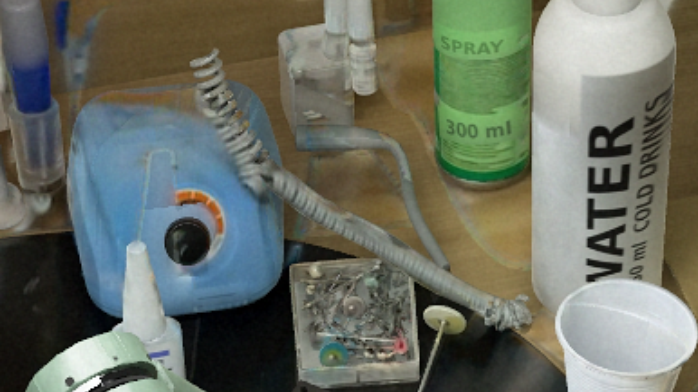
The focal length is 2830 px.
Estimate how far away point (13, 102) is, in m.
1.713
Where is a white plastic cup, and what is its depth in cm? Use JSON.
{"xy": [624, 354], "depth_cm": 160.0}
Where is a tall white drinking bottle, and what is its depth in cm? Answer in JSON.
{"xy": [615, 33], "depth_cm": 153.0}
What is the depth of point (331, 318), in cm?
165.7
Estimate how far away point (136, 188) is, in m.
1.633
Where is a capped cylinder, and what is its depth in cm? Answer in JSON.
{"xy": [29, 78], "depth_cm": 169.3}
